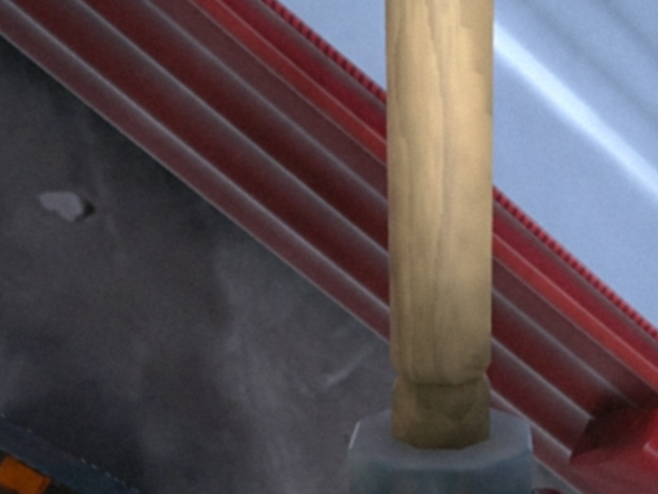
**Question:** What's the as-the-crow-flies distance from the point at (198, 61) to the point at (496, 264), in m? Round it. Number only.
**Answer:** 0.08

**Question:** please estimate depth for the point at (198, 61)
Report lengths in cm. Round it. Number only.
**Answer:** 22

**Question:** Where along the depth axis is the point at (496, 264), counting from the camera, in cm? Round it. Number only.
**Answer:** 21

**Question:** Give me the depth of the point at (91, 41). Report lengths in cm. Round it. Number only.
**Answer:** 25

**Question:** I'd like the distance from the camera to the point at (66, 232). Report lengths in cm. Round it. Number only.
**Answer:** 28

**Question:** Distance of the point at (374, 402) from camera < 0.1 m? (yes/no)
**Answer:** No.

